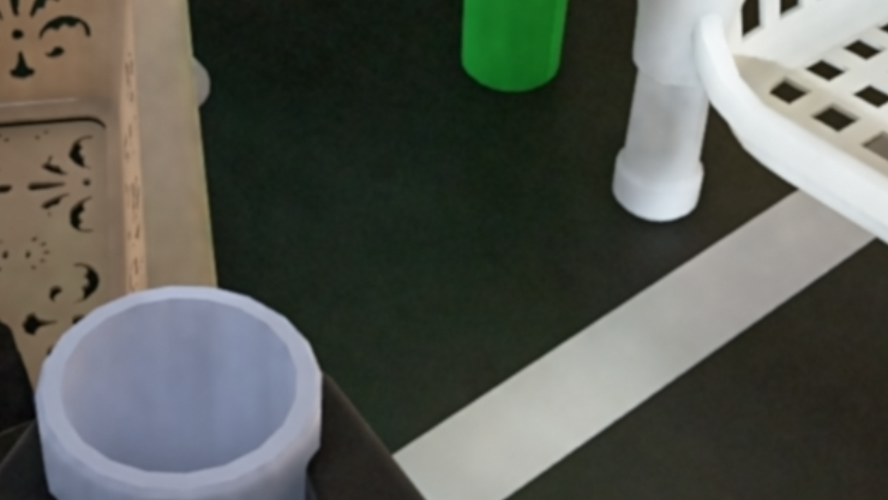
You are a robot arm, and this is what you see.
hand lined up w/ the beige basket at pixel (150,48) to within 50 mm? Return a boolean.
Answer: False
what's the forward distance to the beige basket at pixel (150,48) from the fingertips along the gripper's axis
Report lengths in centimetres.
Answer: 24.3
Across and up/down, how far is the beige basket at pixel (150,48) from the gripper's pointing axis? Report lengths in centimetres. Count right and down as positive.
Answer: -0.9, 9.1
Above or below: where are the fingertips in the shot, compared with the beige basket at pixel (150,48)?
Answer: Below
